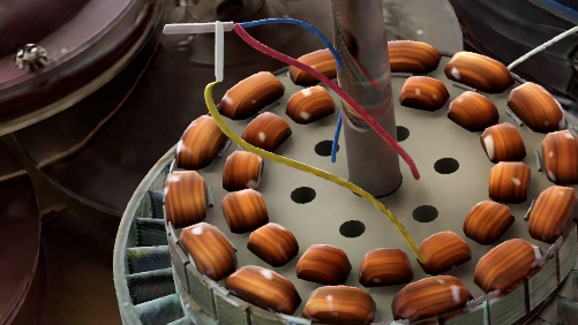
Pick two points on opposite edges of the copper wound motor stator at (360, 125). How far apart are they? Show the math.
Actual span ≈ 11.3 cm
Edge pixels: (189, 125), (572, 125)
Span in pixels = 572 − 189 = 383 px
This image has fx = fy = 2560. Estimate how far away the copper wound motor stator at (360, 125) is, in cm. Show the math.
Depth = focal length × actual span / span in pixels = 2560 × 11.3 / 383 = 75.5 cm
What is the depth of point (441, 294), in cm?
69.0
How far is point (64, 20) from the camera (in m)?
0.949
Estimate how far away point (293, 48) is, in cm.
98.1
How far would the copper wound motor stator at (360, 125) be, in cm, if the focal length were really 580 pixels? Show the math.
Depth = focal length × actual span / span in pixels = 580 × 11.3 / 383 = 17.1 cm
